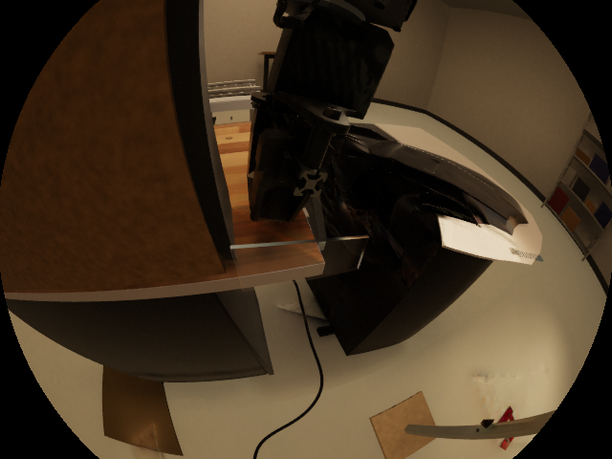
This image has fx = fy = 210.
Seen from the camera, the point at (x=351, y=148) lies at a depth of 11.4 in.
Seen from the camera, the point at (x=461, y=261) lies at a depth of 9.8 in.
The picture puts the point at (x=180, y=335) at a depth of 5.9 in.
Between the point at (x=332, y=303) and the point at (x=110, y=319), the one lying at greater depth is the point at (x=332, y=303).
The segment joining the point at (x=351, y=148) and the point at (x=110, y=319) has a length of 13.6 in.
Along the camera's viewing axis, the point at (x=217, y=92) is 17.9 in out.
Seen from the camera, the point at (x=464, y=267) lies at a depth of 10.4 in.
